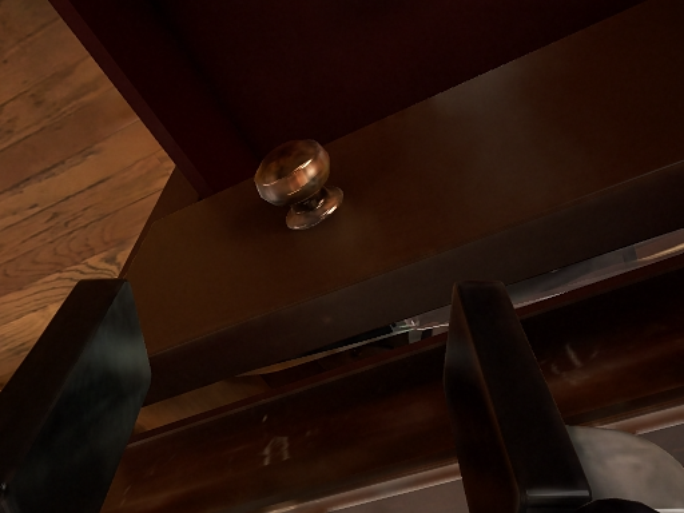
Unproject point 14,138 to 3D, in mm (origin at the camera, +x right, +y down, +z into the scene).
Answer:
(-473, -171, 832)

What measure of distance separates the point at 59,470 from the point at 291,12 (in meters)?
0.302

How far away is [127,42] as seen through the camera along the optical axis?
280 millimetres

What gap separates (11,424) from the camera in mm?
61

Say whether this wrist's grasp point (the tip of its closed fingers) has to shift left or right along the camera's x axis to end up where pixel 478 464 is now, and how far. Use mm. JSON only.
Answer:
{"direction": "right", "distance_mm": 24}

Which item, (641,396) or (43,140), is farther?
(43,140)

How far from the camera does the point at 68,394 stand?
0.067 meters

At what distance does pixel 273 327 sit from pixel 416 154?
0.079 metres

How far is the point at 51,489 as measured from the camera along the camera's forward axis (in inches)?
2.48

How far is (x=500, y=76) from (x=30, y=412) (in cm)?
20.1

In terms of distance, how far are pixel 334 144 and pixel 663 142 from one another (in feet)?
0.429

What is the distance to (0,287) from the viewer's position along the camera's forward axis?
100.6 centimetres

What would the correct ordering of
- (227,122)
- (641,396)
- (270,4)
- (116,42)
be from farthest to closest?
(227,122), (270,4), (116,42), (641,396)

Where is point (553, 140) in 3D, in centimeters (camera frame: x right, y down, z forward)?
(6.2, -3.4, 16.9)

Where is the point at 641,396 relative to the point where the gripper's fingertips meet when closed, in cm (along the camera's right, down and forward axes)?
(5.8, 1.4, 0.3)

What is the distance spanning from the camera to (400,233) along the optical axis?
170 mm

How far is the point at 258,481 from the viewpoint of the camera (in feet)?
0.397

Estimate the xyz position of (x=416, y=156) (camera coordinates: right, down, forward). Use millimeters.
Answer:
(26, -35, 201)

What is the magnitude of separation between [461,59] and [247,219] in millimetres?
181

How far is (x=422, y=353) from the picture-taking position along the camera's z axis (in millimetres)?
148

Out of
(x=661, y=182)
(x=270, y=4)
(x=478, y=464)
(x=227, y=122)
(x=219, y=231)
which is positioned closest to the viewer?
(x=478, y=464)

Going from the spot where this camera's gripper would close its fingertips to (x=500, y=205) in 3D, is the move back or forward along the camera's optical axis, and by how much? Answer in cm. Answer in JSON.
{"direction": "forward", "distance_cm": 6.5}

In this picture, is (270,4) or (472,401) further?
(270,4)

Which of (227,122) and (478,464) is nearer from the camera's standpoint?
(478,464)

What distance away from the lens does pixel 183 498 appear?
0.128 meters

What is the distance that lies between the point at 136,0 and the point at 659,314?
0.969 feet

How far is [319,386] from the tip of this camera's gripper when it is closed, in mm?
68
